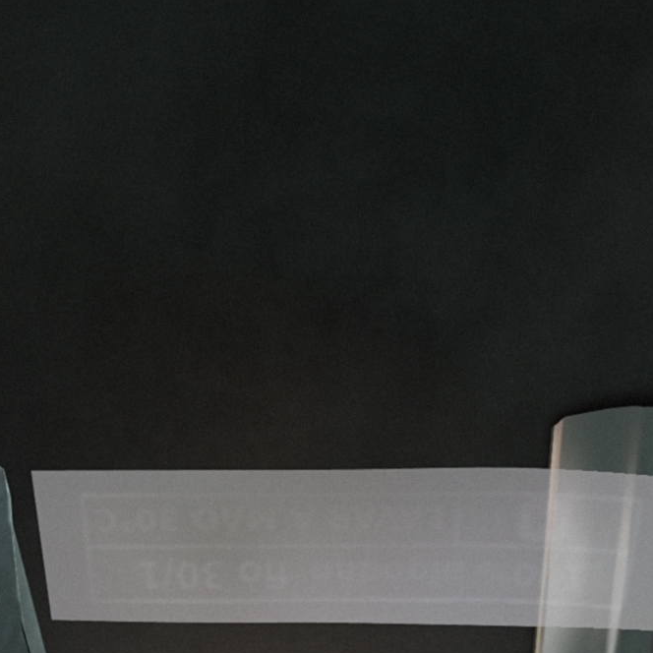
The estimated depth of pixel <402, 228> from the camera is 0.160 meters.
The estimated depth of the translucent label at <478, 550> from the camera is 0.111 meters.
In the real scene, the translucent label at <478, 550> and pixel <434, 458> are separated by 0.067 meters, point to point.
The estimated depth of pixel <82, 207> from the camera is 0.156 meters.
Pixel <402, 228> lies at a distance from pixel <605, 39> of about 0.049 meters.
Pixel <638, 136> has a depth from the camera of 0.155 meters.
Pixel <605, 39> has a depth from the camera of 0.149 meters.
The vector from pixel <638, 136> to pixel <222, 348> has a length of 0.089 meters.
